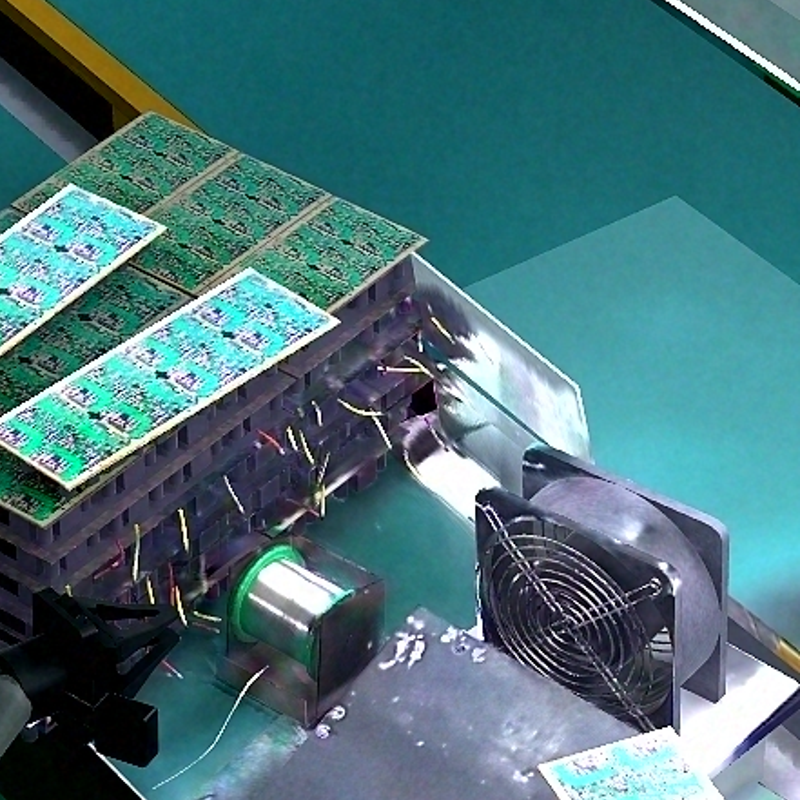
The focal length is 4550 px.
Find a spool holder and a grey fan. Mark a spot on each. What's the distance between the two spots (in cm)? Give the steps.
Spool holder: at (320, 606), depth ≈ 351.6 cm
Grey fan: at (572, 575), depth ≈ 333.6 cm
Difference across the image ≈ 17.8 cm
Depth difference = 351.6 - 333.6 = 18.0 cm
Straight-line distance = √(difference across the image² + depth difference²) = √(17.8² + 18.0²) = 25.3 cm
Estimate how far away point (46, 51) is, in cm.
428.0
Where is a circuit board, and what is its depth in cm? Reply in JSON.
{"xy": [138, 414], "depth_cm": 350.1}
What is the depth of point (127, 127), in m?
3.845
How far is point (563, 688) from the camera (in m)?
3.380
